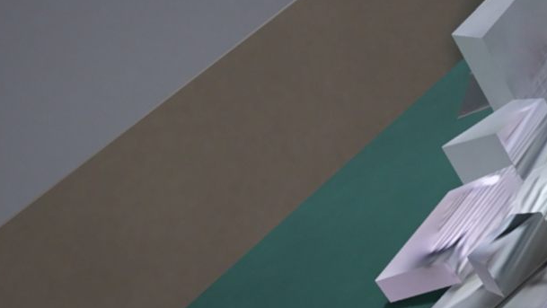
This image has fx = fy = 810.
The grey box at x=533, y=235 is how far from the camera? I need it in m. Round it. Roughly 1.2 m from the viewpoint.
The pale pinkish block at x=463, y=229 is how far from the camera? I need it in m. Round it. Roughly 1.4 m from the viewpoint.
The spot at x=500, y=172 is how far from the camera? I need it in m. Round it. Roughly 1.5 m from the viewpoint.
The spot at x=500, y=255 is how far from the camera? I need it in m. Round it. Roughly 1.2 m from the viewpoint.
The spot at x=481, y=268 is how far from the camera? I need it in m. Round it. Roughly 1.2 m from the viewpoint.
